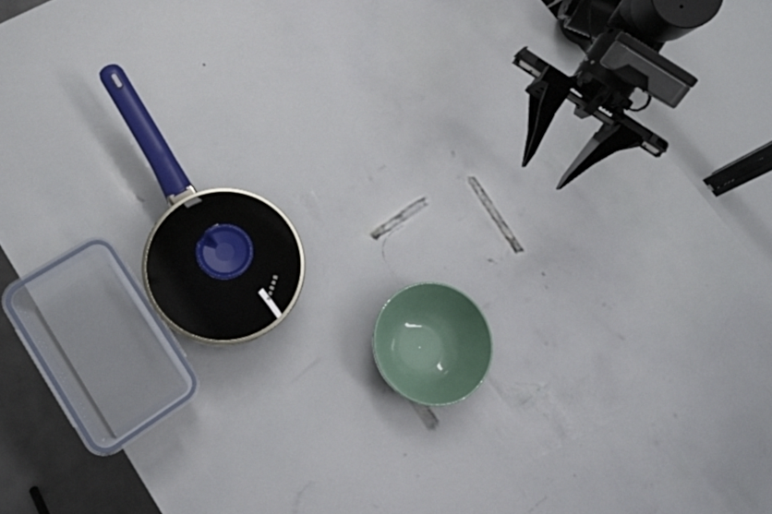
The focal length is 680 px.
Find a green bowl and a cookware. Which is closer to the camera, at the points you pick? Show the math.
Green bowl: at (427, 326), depth ≈ 77.1 cm
Cookware: at (251, 265), depth ≈ 67.6 cm
Comparison: 67.6 < 77.1
Closer: cookware
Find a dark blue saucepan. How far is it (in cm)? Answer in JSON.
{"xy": [155, 144], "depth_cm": 70.1}
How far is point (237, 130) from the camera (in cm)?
81.7
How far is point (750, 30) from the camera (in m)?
1.04
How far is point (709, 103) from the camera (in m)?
0.99
